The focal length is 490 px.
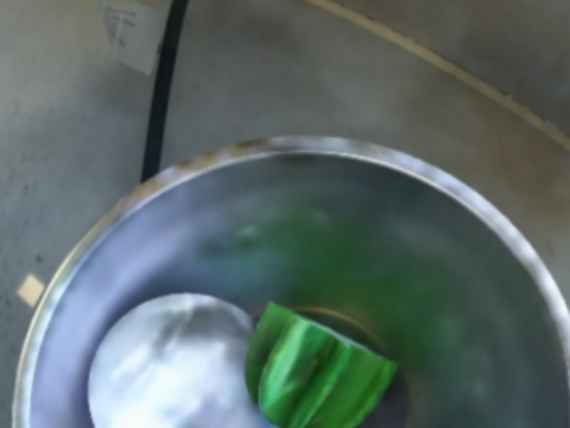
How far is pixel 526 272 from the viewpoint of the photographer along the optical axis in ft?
0.495

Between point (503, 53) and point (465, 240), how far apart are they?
13.0 cm

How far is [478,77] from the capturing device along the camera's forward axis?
26.9 cm

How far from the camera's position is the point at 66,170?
0.257 m

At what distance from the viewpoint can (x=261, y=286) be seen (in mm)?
220

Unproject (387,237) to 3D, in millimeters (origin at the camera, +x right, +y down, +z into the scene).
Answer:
(42, 9, 199)

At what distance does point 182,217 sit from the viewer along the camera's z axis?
0.602ft

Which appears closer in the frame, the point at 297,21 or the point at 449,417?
the point at 449,417

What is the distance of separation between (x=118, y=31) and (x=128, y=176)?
0.256 feet

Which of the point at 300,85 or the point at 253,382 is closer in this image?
the point at 253,382

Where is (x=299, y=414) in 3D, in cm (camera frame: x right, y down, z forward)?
(0.6, 7.4, 17.1)

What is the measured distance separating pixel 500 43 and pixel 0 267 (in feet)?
0.981

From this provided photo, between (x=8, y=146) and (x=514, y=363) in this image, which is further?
(x=8, y=146)

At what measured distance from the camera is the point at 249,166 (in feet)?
0.562

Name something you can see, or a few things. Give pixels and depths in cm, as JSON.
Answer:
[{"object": "dark cord", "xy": [162, 107], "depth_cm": 22.6}, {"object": "small steel lid", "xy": [192, 420], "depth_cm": 17.7}]

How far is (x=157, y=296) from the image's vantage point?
0.199 meters

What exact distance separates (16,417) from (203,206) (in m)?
0.104

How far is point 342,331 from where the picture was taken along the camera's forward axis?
0.723 ft
